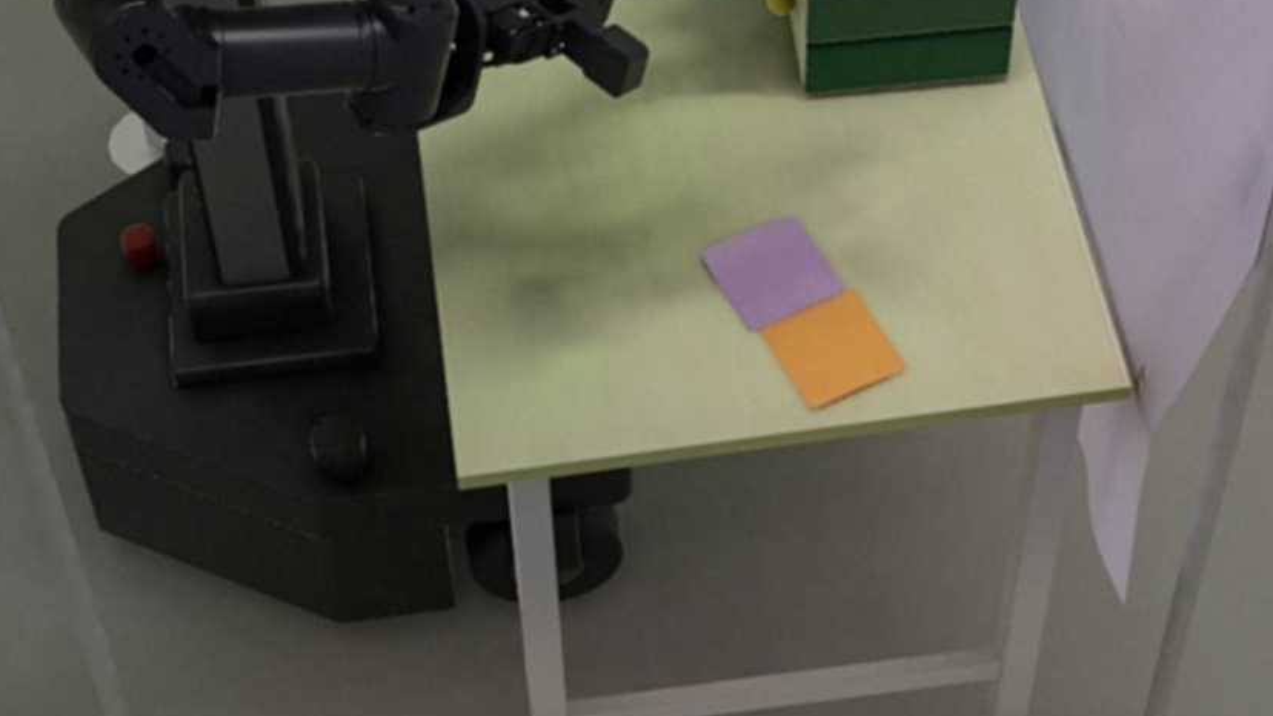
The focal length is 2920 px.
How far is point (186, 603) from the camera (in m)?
3.304
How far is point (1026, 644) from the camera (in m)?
2.994
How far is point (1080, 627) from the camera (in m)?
3.255
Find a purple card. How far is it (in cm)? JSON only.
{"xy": [763, 268], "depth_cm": 265.0}
